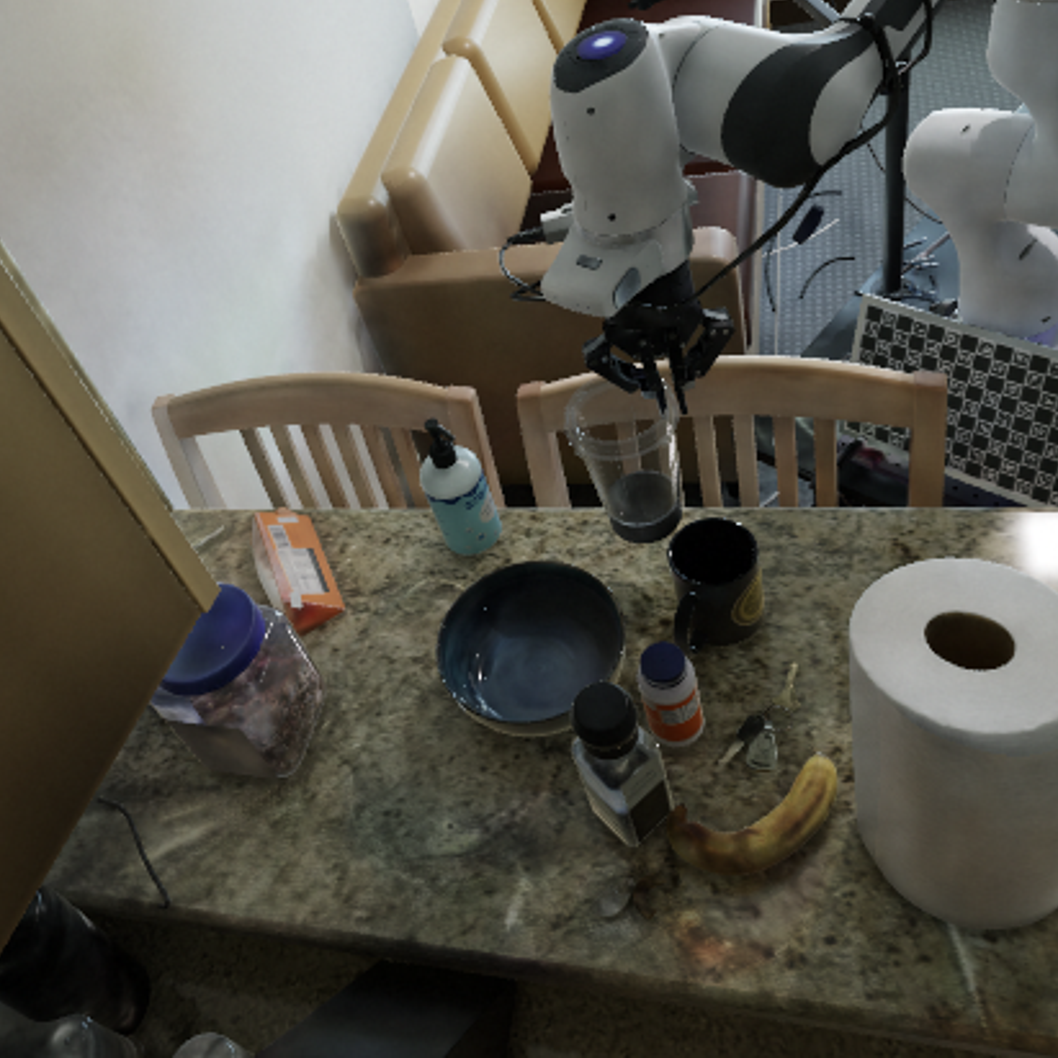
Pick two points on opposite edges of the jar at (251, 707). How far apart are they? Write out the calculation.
Physical span ≈ 15.0 cm
Endpoints: (195, 756), (311, 656)
Span in the image = √((311 − 195)² + (756 − 656)²) = 153 px
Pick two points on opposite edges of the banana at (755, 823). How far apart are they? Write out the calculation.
Physical span ≈ 14.1 cm
Endpoints: (677, 853), (836, 794)
Span in the image = √((836 − 677)² + (853 − 794)²) = 170 px
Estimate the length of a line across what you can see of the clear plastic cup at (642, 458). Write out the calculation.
Physical span ≈ 8.6 cm
Endpoints: (584, 460), (676, 457)
Span in the image = √((676 − 584)² + (460 − 457)²) = 92 px
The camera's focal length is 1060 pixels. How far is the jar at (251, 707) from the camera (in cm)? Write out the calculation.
Depth = focal length × physical span / span in the image = 1060 × 15.0 / 153 = 103.9 cm
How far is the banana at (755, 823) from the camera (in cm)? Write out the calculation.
Depth = focal length × physical span / span in the image = 1060 × 14.1 / 170 = 87.9 cm
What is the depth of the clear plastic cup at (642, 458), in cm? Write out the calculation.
Depth = focal length × physical span / span in the image = 1060 × 8.6 / 92 = 99.1 cm
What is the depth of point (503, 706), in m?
1.042
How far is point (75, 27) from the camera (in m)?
1.402
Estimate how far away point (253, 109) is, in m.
1.835
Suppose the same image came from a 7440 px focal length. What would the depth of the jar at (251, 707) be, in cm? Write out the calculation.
Depth = focal length × physical span / span in the image = 7440 × 15.0 / 153 = 729.4 cm
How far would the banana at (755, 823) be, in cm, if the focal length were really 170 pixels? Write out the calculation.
Depth = focal length × physical span / span in the image = 170 × 14.1 / 170 = 14.1 cm
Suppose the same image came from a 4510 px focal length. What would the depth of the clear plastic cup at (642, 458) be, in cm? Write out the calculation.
Depth = focal length × physical span / span in the image = 4510 × 8.6 / 92 = 421.6 cm
